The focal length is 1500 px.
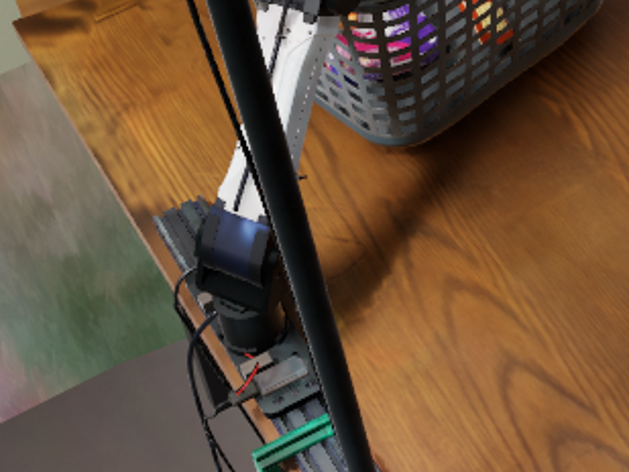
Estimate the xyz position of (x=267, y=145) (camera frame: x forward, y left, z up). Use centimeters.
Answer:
(92.3, 2.9, 5.6)

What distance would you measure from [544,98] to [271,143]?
0.80 metres

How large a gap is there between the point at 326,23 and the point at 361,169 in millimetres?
328

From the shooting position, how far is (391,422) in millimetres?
1423

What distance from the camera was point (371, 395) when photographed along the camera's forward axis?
1.45 metres

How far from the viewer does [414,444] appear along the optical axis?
140.4cm

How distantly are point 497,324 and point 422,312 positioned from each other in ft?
0.25

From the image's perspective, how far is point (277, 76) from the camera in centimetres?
133.8

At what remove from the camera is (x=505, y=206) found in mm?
1575

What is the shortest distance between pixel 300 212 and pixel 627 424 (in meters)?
0.54

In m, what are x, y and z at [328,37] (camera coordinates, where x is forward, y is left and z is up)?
(1.348, -0.013, 0.178)

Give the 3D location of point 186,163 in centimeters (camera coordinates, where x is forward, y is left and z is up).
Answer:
(167.8, 14.3, 8.1)

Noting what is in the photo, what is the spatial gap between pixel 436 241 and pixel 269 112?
0.68 m

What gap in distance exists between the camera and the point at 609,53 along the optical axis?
5.572 feet

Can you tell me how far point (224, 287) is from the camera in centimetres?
141.9

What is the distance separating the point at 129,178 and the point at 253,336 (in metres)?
0.33

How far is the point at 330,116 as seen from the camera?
5.558 ft

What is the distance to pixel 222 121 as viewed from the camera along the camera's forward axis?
5.620 feet
